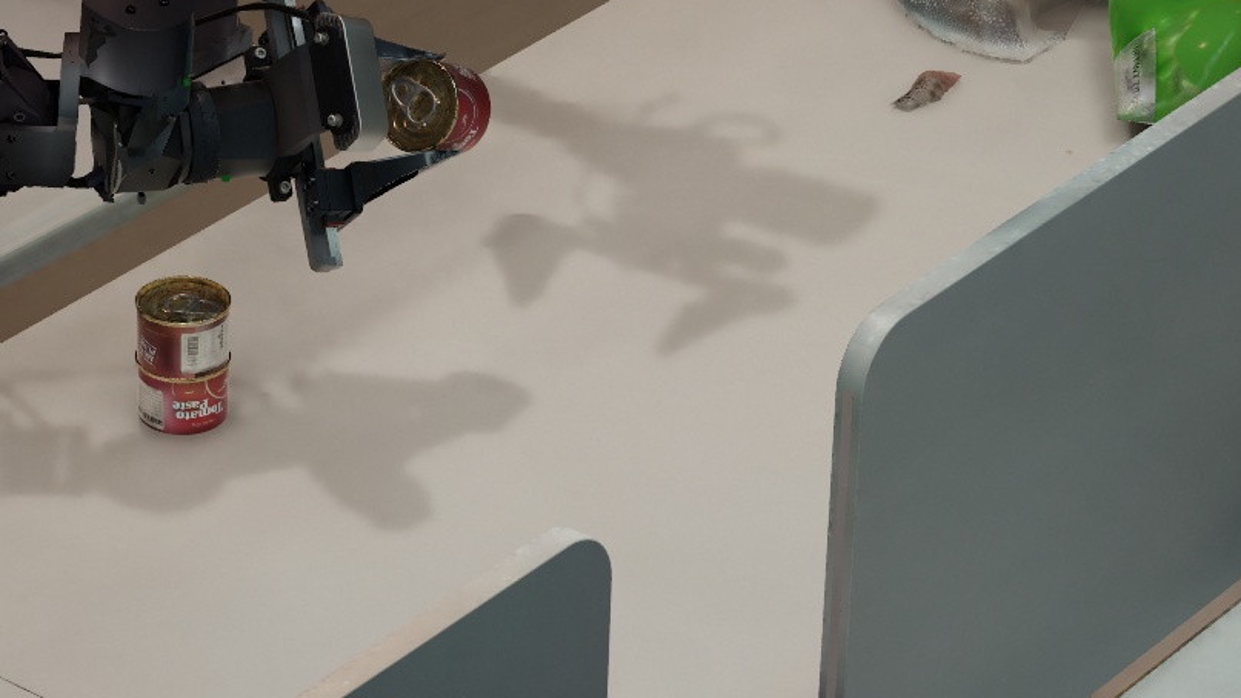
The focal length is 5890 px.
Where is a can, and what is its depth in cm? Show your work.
Pixel: (189, 325)
Opposite edges: (137, 326), (229, 326)
Size in the image = 229 - 137 = 92 px
Physical size ~ 5.2 cm
Depth = focal length * physical size / size in the image = 5890 * 5.2 / 92 = 332.9 cm
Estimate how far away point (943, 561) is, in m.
2.933
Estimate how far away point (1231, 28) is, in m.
3.700
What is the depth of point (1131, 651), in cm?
314.3
